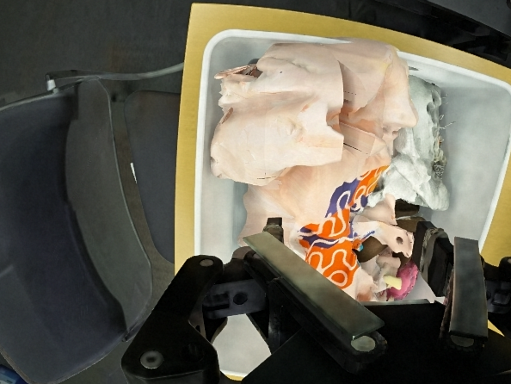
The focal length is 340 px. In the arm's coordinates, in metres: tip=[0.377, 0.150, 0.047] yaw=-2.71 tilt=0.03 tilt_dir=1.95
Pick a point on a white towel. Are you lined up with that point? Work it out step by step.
White towel: pixel (424, 188)
Where the gripper would land: (325, 166)
Error right in the picture: about 0.123 m
Error up in the picture: about -0.037 m
Picture right, in the arm's axes = (cos(yaw), sin(yaw)) = (cos(-2.71), sin(-2.71)) = (-0.908, -0.418)
Picture up, in the arm's axes = (-sin(yaw), cos(yaw)) = (0.418, -0.908)
Move = error right * picture right + error up * picture up = 0.123 * (-0.908, -0.418) + (-0.037) * (0.418, -0.908) = (-0.127, -0.018) m
Goal = tip + move = (0.377, 0.150) + (-0.127, -0.018) = (0.250, 0.132) m
Length of the move = sqrt((-0.127)^2 + (-0.018)^2) = 0.128 m
Lined up (within 0.02 m)? 0.128 >= 0.02, so no
